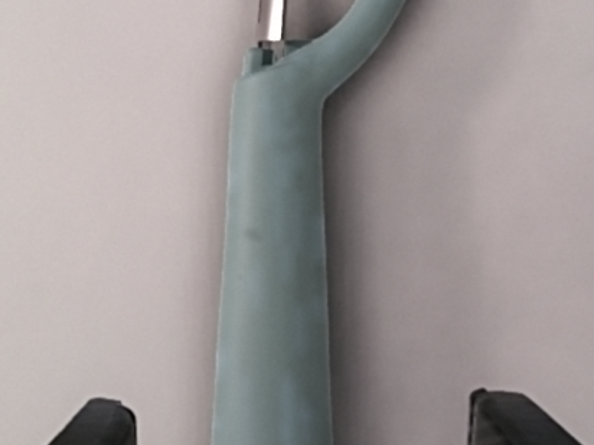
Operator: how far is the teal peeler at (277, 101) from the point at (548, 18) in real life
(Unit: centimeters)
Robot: 6.0 centimeters
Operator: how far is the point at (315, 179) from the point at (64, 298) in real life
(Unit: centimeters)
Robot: 6.0 centimeters
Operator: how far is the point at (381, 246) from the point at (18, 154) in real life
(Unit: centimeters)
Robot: 7.7 centimeters
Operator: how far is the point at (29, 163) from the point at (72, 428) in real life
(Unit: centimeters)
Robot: 11.0 centimeters
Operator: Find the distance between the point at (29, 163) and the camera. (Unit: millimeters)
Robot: 210 millimeters
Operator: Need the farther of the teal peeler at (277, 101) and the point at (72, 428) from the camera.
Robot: The teal peeler at (277, 101)
